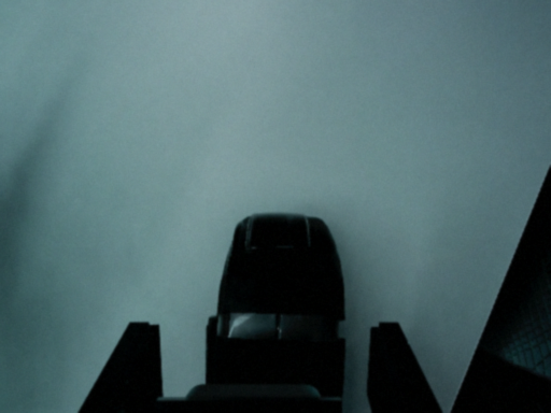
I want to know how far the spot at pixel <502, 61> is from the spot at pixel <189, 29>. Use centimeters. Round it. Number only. 16
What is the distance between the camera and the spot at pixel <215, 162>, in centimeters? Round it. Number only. 26
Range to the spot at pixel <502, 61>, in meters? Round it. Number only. 0.26
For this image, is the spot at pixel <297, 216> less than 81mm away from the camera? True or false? False
